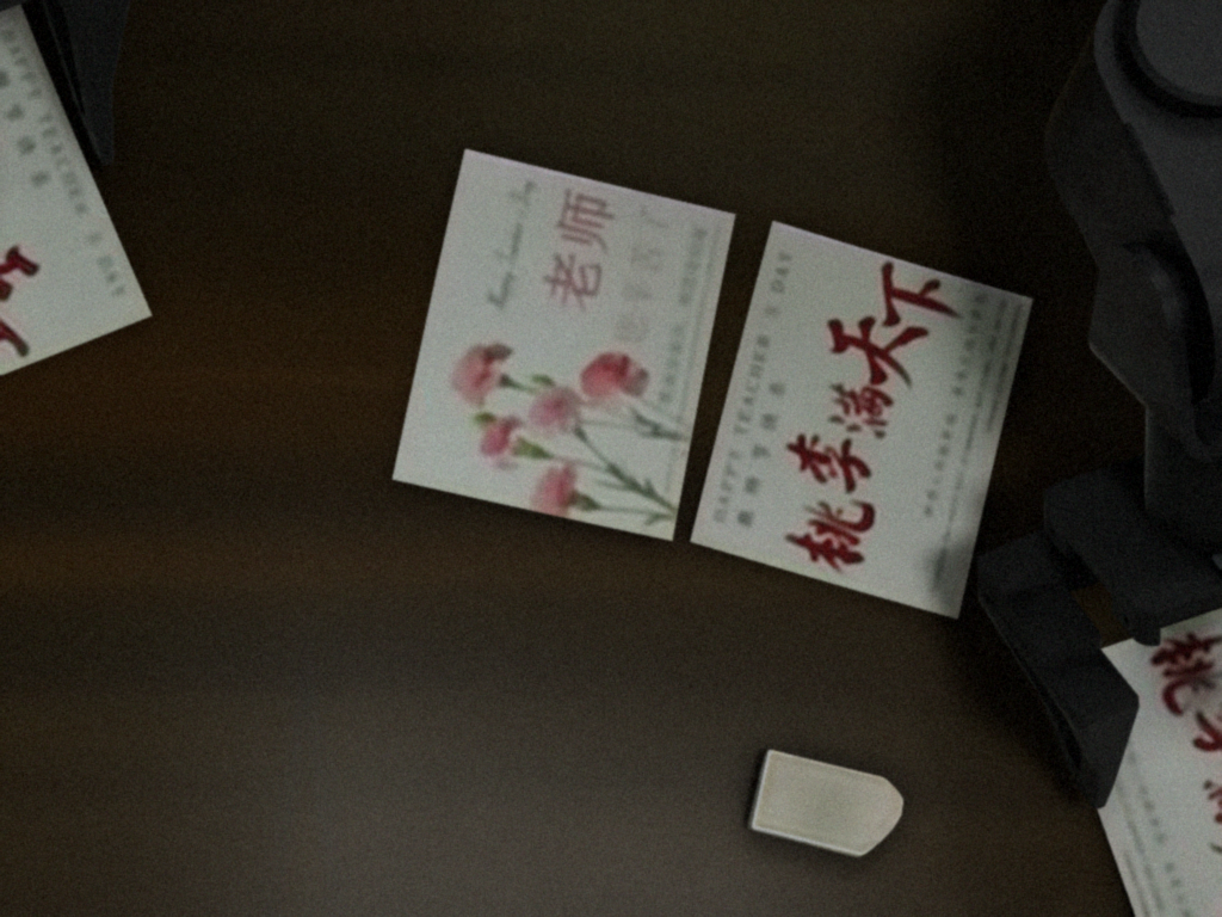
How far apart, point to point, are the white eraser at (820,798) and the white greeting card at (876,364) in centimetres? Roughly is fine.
14
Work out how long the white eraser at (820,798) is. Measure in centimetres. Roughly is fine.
5
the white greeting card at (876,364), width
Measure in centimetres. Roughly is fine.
9
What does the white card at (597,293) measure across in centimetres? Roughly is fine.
9
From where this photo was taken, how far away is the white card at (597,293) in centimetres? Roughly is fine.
86
